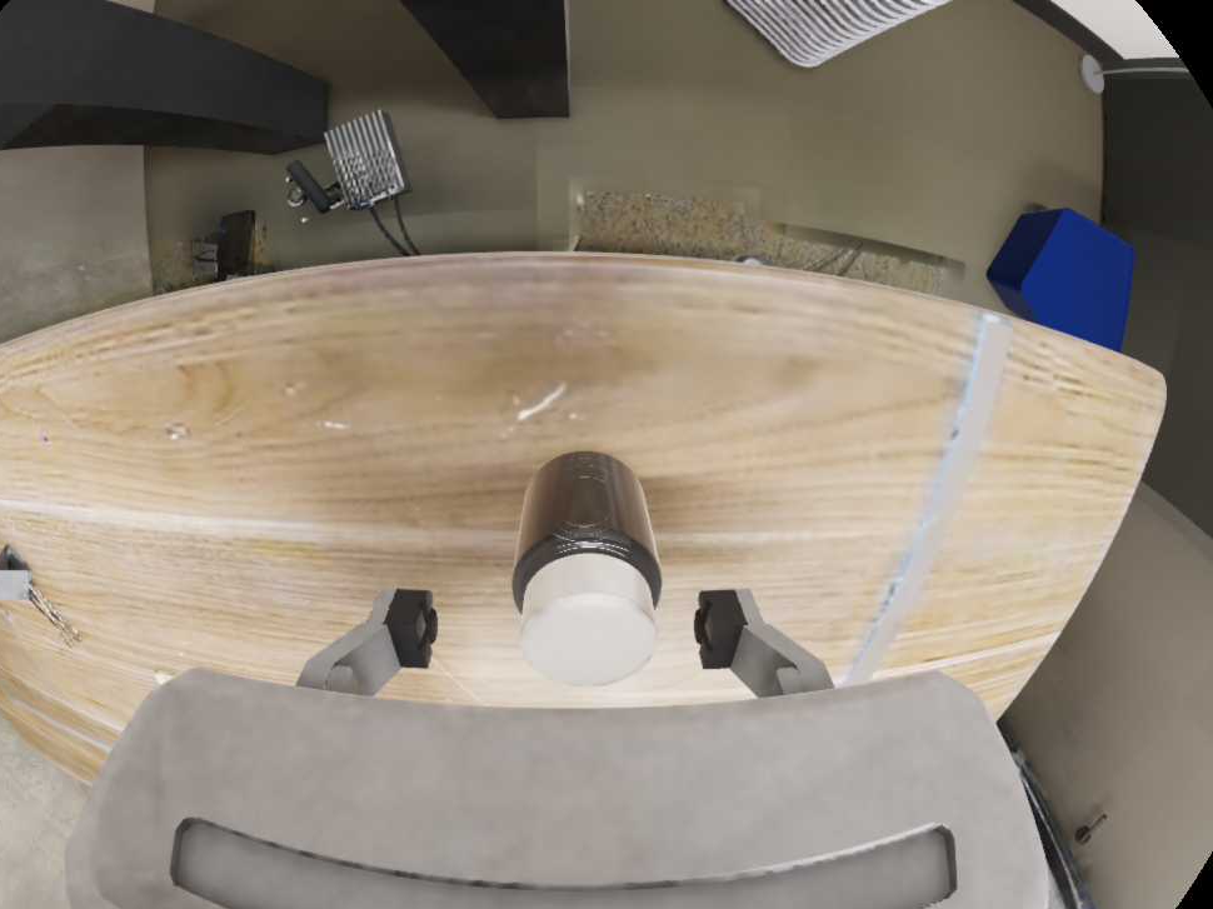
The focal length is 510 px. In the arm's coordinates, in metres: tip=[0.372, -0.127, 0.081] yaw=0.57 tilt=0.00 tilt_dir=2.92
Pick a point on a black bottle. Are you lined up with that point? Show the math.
Black bottle: pixel (584, 482)
Going straight down, the gripper lands at: (567, 504)
Gap right in the picture ≈ 0.005 m
Gap up in the picture ≈ 0.023 m
Picture right, in the arm's axes = (cos(yaw), sin(yaw)) = (cos(0.57), sin(0.57)) = (0.842, 0.540)
Picture up, in the arm's axes = (-sin(yaw), cos(yaw)) = (-0.540, 0.842)
Move = gap right × picture right + gap up × picture up = 0.005 × (0.842, 0.540) + 0.023 × (-0.540, 0.842) = (-0.008, 0.022) m
Goal = tip + move = (0.372, -0.127) + (-0.008, 0.022) = (0.364, -0.105) m
Distance to move = √((-0.008)² + 0.022²) = 0.023 m
Lined up (within 0.02 m)? 0.023 ≥ 0.02, so no
